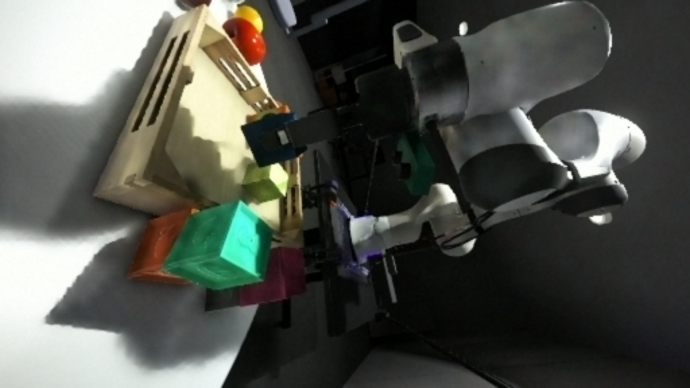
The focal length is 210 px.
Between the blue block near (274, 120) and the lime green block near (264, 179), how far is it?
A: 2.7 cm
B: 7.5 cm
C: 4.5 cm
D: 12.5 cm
D
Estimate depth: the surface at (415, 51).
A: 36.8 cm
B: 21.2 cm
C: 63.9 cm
B
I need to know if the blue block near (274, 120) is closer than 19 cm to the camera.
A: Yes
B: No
B
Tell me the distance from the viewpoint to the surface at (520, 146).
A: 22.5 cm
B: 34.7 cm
A
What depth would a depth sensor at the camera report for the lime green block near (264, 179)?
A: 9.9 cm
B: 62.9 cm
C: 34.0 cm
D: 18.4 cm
C
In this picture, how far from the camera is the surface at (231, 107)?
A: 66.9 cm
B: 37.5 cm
B
